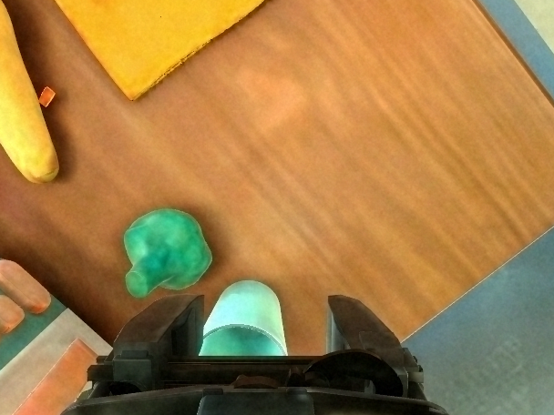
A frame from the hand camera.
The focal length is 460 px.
- the green broccoli at (161, 234) ↔ the surface at (54, 178) distance: 8.2 cm
- the surface at (427, 50) distance to camera: 25.4 cm
- the surface at (428, 267) camera range: 28.3 cm
- the surface at (87, 44) camera range: 25.1 cm
- the green broccoli at (161, 234) observed depth: 24.9 cm
- the surface at (54, 178) depth: 27.4 cm
- distance camera to the surface at (145, 28): 24.8 cm
- distance between the surface at (427, 50) and the surface at (428, 267): 12.9 cm
